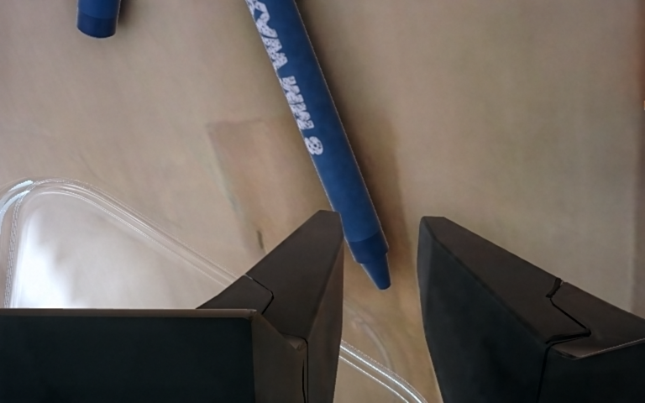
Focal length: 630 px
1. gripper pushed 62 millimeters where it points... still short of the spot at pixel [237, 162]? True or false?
False
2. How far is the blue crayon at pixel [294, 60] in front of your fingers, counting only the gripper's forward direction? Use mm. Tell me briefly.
About 16 millimeters, forward only.
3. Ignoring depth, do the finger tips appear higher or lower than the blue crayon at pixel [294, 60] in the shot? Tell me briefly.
The finger tips are lower in the shot.
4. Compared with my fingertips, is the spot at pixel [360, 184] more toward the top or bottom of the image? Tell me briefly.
The spot at pixel [360, 184] is nearer the top of the image than the fingertips.
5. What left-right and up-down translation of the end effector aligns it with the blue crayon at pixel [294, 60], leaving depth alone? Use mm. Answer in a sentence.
That's 14 millimeters left and 29 millimeters up.
